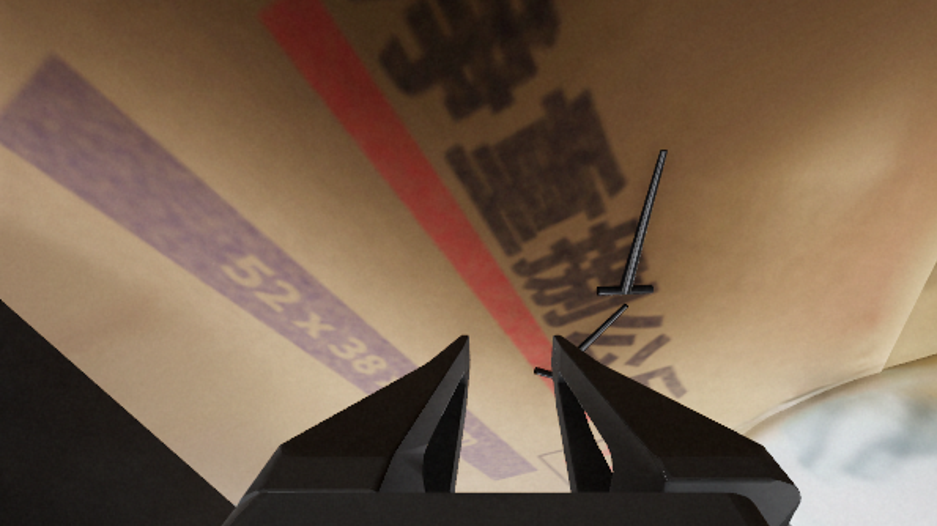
How far away does the black pin at [643, 219] sit from the point where this was shot?
~13.6 centimetres.
Please report the left/right offset of the black pin at [643, 219] from the gripper.
Right by 5.8 centimetres.
to reach the spot at pixel [425, 153] the gripper should move how much each direction in its frame
Left by 3.3 centimetres; up by 7.1 centimetres; forward by 2.9 centimetres.
